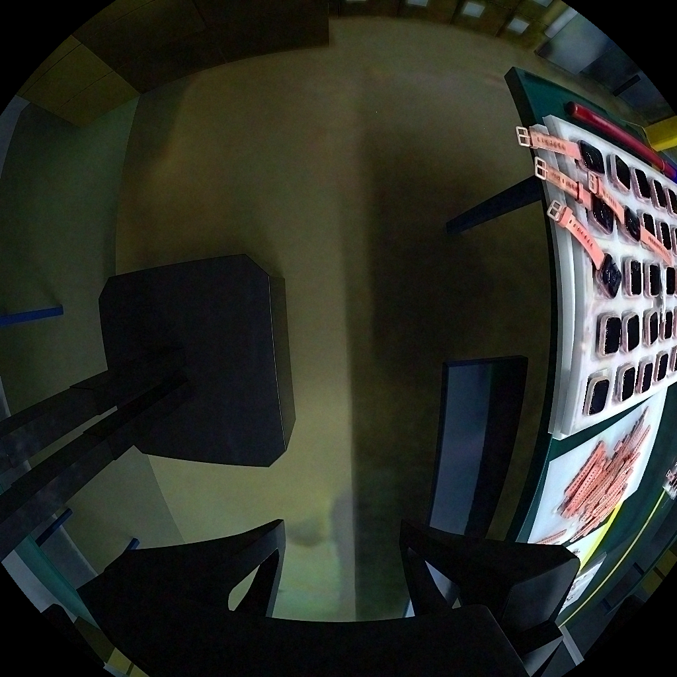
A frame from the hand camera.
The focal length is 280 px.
| claw tip to the watch located at [563, 217] distance | 0.295 meters |
| fingertip-to-white foam tray located at [567, 338] distance | 0.281 meters |
| axial distance tip to the surface at [643, 270] | 0.085 meters |
| fingertip-to-surface at [643, 270] lateral offset | right 0.394 meters |
